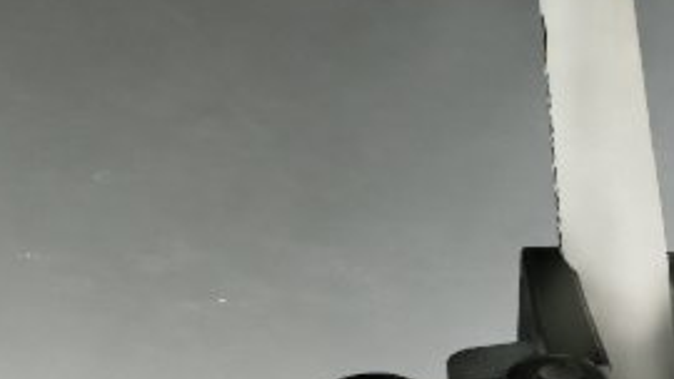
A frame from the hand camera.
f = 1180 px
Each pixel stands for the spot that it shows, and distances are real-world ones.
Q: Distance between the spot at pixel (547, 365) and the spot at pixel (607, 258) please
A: 3.4 centimeters
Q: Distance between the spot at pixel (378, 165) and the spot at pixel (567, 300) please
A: 12.4 centimeters
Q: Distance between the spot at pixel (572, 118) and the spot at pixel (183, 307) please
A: 20.1 centimeters
